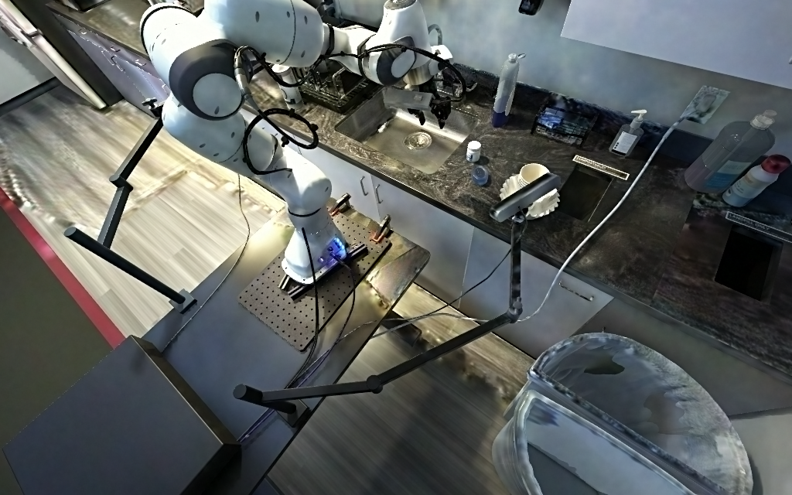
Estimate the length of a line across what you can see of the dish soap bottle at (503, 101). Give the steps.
Physical size ≈ 23.8 cm
Endpoints: (498, 127), (511, 62)
Size in the image = √((511 − 498)² + (127 − 62)²) = 66 px
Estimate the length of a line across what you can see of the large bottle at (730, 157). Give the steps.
Physical size ≈ 12.3 cm
Endpoints: (714, 140), (743, 171)
Size in the image = √((743 − 714)² + (171 − 140)²) = 42 px
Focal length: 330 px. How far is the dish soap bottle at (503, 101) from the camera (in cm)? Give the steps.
Distance from the camera = focal length × physical size / size in the image = 330 × 23.8 / 66 = 119.0 cm
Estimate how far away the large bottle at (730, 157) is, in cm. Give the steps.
Distance from the camera = focal length × physical size / size in the image = 330 × 12.3 / 42 = 96.6 cm
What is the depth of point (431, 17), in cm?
136.4
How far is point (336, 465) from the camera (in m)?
1.475
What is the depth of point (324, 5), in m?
1.661
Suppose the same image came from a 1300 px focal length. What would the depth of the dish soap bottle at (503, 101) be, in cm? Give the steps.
Distance from the camera = focal length × physical size / size in the image = 1300 × 23.8 / 66 = 468.8 cm
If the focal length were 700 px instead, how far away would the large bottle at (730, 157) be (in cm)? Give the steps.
Distance from the camera = focal length × physical size / size in the image = 700 × 12.3 / 42 = 205.0 cm
